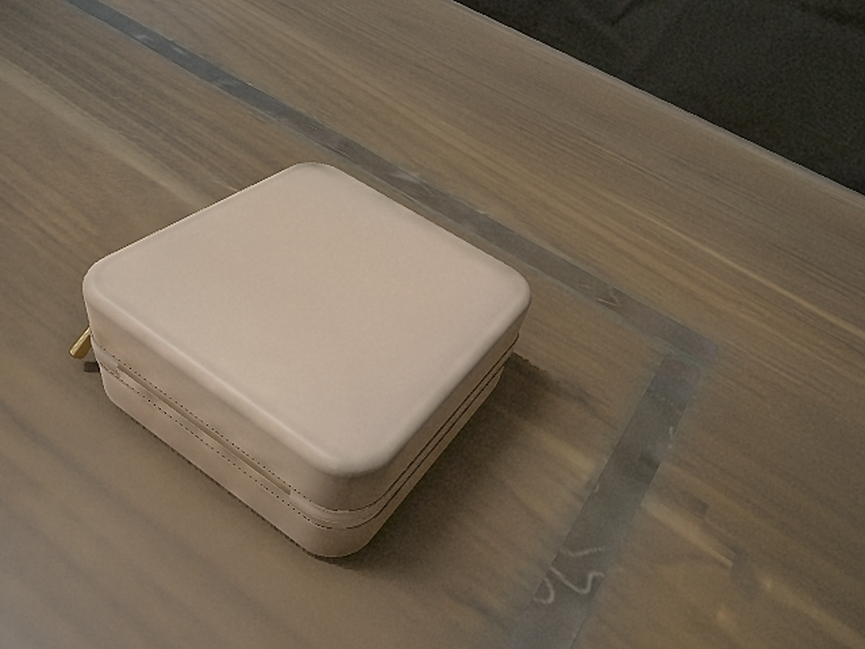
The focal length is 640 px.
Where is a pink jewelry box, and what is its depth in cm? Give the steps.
Location: (379, 333)
Edges: (169, 225), (451, 441)
Size in pixels = sqrt((451 - 169)^2 + (441 - 225)^2) = 355 px
Physical size: about 10.4 cm
Depth = focal length * physical size / size in pixels = 640 * 10.4 / 355 = 18.7 cm
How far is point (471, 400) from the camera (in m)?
0.199
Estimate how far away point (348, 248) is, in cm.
20.0
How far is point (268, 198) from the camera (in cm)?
20.9
